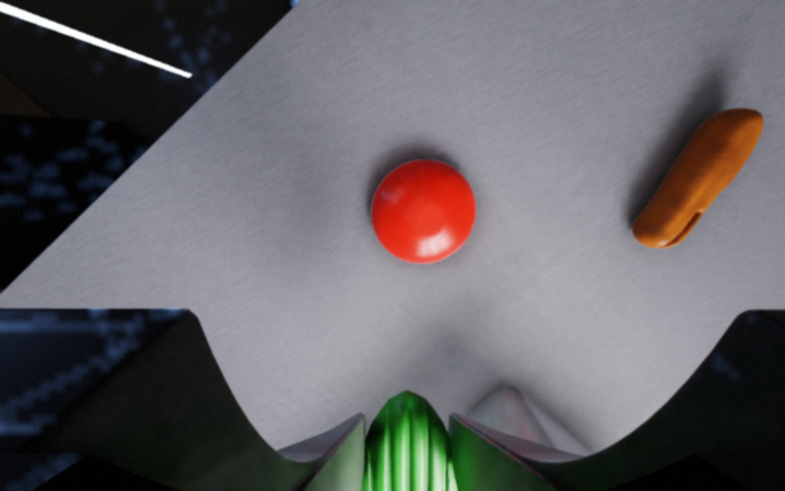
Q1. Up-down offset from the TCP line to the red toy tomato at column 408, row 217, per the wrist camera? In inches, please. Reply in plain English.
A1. Roughly 2.4 in up.

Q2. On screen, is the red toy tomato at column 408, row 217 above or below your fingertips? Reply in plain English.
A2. In the picture, the red toy tomato at column 408, row 217 is above the fingertips.

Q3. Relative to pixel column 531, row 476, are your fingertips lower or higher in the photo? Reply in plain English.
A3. The fingertips are higher in the photo.

